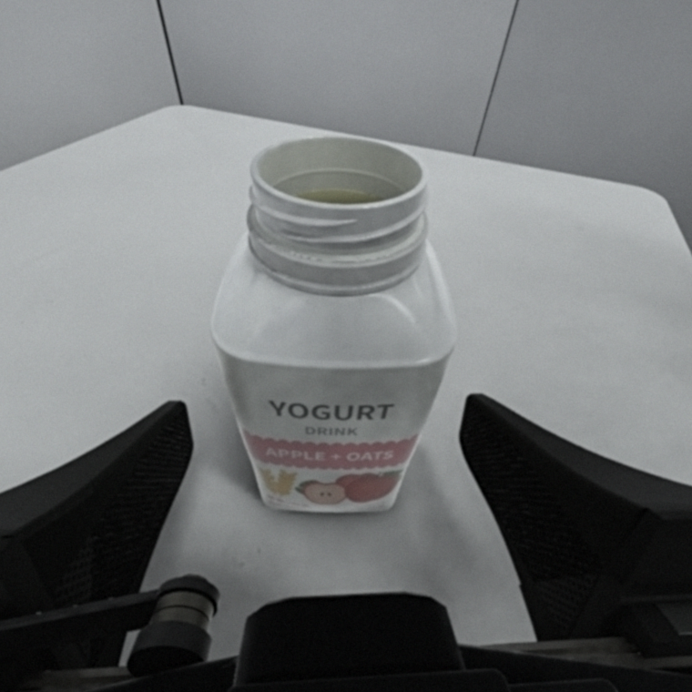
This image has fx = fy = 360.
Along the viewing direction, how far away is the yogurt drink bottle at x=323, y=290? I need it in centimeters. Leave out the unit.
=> 7.0
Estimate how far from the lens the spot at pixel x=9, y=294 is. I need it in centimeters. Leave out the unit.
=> 22.2
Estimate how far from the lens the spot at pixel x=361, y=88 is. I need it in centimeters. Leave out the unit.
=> 42.9
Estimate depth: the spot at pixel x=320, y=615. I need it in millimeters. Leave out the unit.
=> 31
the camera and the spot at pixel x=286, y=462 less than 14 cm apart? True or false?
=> true
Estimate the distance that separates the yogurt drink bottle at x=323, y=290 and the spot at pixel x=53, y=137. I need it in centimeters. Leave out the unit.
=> 47.8
